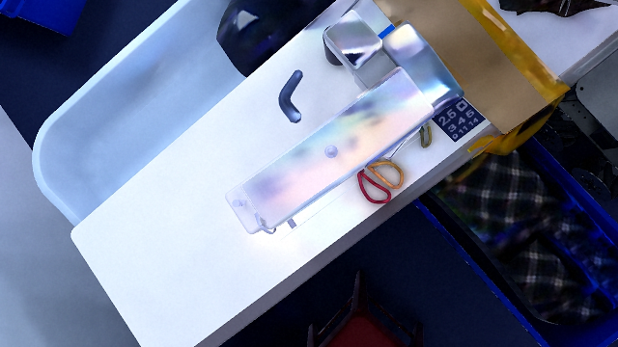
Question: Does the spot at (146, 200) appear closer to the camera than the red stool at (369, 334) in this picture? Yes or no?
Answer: Yes.

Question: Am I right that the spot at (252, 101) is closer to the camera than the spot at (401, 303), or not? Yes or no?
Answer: Yes.

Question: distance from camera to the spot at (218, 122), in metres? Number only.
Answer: 1.096

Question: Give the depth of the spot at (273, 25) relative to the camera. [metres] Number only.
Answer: 1.100

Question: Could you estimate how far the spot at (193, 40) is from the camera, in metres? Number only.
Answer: 1.257

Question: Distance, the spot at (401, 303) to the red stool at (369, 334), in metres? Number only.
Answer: 0.478

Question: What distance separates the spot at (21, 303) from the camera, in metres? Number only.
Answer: 1.433

